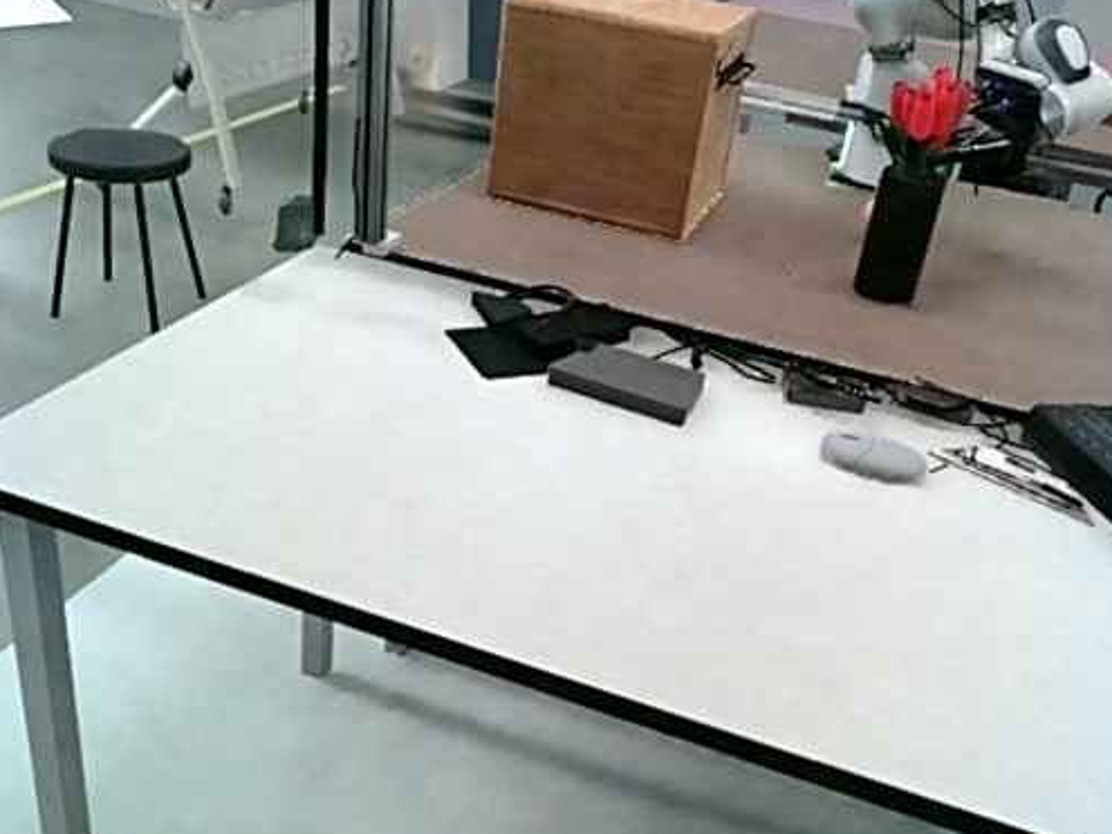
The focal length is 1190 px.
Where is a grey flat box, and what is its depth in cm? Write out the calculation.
Pixel: (628, 386)
Endpoints: (560, 358), (697, 402)
Apparent span = √((697 - 560)² + (402 - 358)²) = 144 px
True span ≈ 17.6 cm
Distance from the camera = focal length × true span / apparent span = 1190 × 17.6 / 144 = 145.4 cm
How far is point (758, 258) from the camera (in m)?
1.949
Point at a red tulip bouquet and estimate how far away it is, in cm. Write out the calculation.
Pixel: (922, 135)
Endpoints: (890, 95), (950, 136)
Apparent span = √((950 - 890)² + (136 - 95)²) = 73 px
True span ≈ 10.7 cm
Distance from the camera = focal length × true span / apparent span = 1190 × 10.7 / 73 = 174.4 cm
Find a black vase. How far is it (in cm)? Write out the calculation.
Pixel: (906, 193)
Endpoints: (882, 302), (915, 172)
Apparent span = √((915 - 882)² + (302 - 172)²) = 134 px
True span ≈ 19.9 cm
Distance from the camera = focal length × true span / apparent span = 1190 × 19.9 / 134 = 176.7 cm
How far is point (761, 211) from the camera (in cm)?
217.5
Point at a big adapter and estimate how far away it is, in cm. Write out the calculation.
Pixel: (545, 348)
Endpoints: (515, 342), (629, 323)
Apparent span = √((629 - 515)² + (342 - 323)²) = 116 px
True span ≈ 15.9 cm
Distance from the camera = focal length × true span / apparent span = 1190 × 15.9 / 116 = 163.1 cm
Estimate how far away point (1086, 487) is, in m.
1.357
